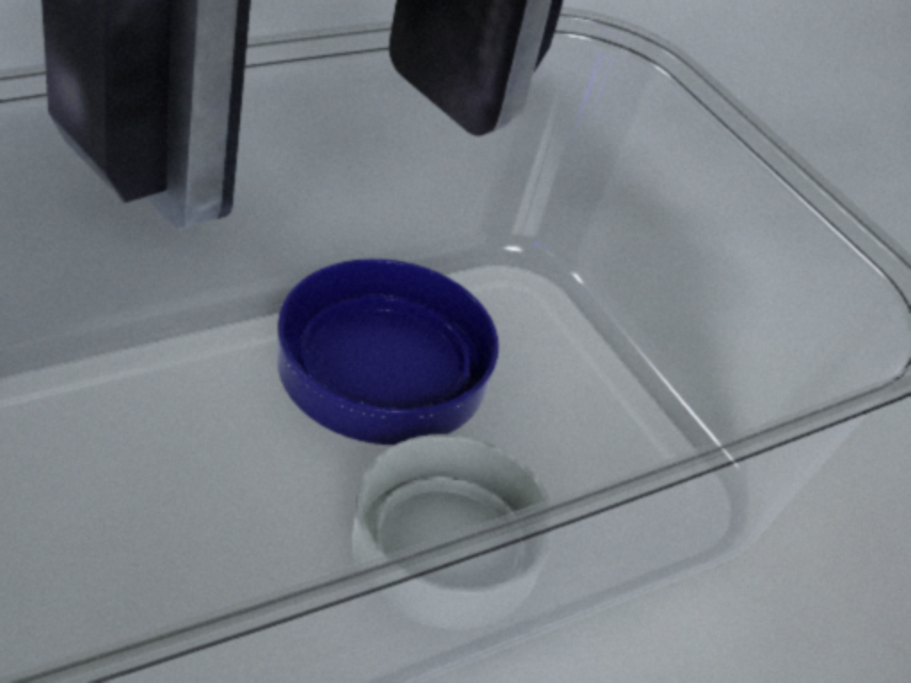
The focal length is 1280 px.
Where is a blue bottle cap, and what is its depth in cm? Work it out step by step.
Position in the image: (337, 356)
Opposite edges: (277, 351), (497, 351)
Span in the image = 497 - 277 = 220 px
True span ~ 4.2 cm
Depth = focal length * true span / span in the image = 1280 * 4.2 / 220 = 24.4 cm
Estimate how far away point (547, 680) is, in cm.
20.5
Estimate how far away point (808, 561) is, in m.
0.233
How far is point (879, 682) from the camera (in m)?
0.216
